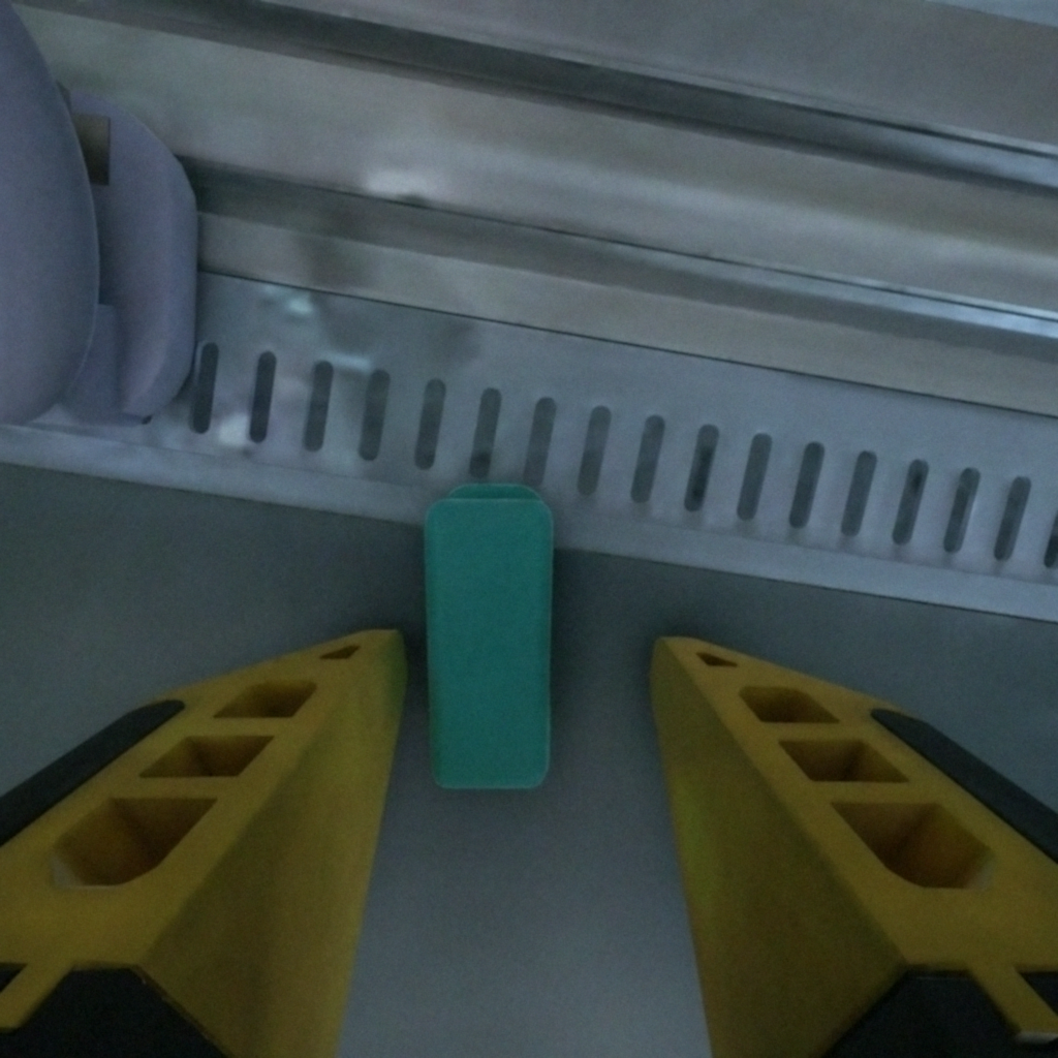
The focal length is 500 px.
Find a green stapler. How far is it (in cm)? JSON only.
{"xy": [481, 583], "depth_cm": 7.6}
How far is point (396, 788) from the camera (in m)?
0.104
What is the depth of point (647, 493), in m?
0.139
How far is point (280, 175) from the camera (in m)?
0.093
